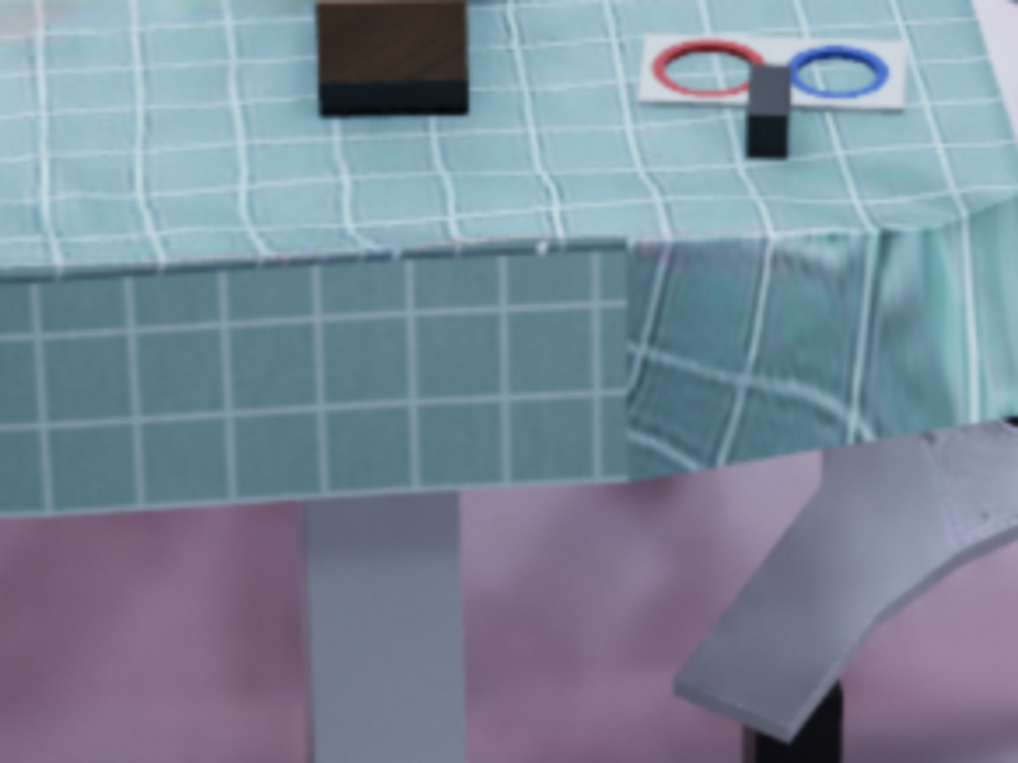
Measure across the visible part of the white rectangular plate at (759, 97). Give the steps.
True span ≈ 12.7 cm
Endpoints: (637, 94), (902, 102)
Span in pixels = √((902 − 637)² + (102 − 94)²) = 265 px
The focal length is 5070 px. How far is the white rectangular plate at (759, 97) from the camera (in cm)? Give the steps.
Distance = focal length × true span ÷ span in pixels = 5070 × 12.7 ÷ 265 = 243.0 cm
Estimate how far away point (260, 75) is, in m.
2.471
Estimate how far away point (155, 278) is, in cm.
232.2
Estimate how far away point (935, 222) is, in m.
2.348
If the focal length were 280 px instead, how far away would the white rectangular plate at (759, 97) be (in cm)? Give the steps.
Distance = focal length × true span ÷ span in pixels = 280 × 12.7 ÷ 265 = 13.4 cm
